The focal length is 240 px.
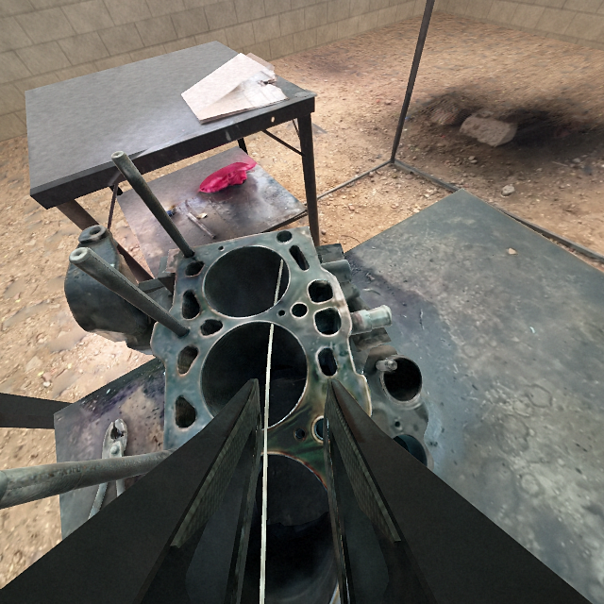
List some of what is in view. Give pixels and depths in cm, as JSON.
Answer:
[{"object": "slip joint pliers", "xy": [118, 445], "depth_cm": 35.4}, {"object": "thin whitish rod", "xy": [262, 530], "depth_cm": 12.4}, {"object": "pink rag", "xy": [213, 181], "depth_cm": 147.6}, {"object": "flattened carton", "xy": [243, 91], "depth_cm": 95.0}]

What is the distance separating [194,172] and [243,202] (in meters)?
0.518

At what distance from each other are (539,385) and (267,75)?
1382mm

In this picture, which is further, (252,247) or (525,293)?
(525,293)

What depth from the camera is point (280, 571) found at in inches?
6.67

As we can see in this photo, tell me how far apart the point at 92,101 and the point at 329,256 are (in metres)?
1.443

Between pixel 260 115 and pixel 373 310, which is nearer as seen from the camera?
pixel 373 310

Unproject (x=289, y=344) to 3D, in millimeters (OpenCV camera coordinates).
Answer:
(-12, 39, 215)

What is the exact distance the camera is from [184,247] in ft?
0.699

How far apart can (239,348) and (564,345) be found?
0.534 meters

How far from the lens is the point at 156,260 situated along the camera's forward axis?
122.1 centimetres

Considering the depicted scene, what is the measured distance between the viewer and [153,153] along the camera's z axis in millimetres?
758

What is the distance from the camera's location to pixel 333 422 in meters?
0.072

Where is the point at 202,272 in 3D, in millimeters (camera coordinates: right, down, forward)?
(-90, -27, 213)

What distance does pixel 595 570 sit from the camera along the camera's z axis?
0.272 meters

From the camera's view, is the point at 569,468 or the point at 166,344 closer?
the point at 166,344

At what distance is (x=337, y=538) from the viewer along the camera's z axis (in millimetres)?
64

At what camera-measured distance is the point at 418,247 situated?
524mm
